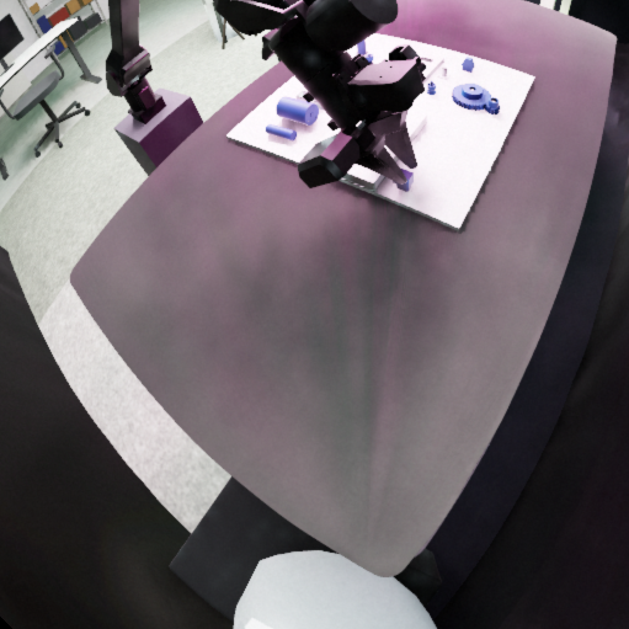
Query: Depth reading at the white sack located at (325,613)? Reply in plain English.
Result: I'd estimate 51.7 cm.
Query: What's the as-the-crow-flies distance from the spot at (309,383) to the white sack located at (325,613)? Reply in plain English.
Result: Approximately 52.9 cm.
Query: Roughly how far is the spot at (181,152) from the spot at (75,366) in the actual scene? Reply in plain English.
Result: Around 135.8 cm, point to point.
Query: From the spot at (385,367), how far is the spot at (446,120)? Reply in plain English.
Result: The distance is about 35.6 cm.
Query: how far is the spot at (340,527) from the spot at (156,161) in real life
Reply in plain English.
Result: 68.9 cm
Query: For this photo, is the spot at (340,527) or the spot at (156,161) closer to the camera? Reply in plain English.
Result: The nearer one is the spot at (340,527).
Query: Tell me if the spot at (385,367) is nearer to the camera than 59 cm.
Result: Yes
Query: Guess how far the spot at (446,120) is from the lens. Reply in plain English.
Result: That's 42.5 cm.
